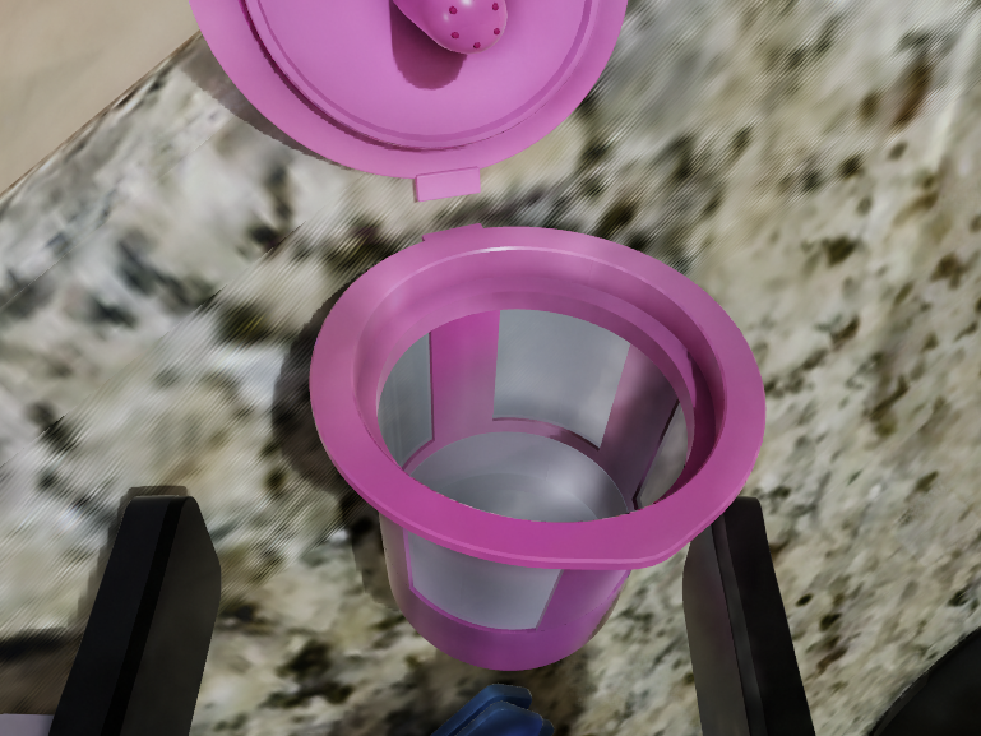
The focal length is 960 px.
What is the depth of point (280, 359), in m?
0.129
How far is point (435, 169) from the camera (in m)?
0.121
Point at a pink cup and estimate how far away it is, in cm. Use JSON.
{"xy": [500, 523], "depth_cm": 9.7}
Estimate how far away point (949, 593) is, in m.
0.244
